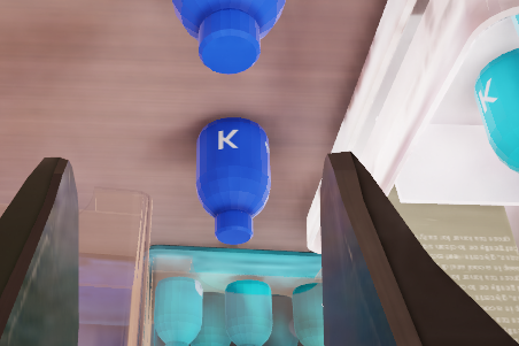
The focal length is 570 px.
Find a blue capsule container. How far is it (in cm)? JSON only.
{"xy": [247, 178], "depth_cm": 19.0}
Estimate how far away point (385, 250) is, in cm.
8.0
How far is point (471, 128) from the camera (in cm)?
19.5
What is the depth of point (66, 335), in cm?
9.6
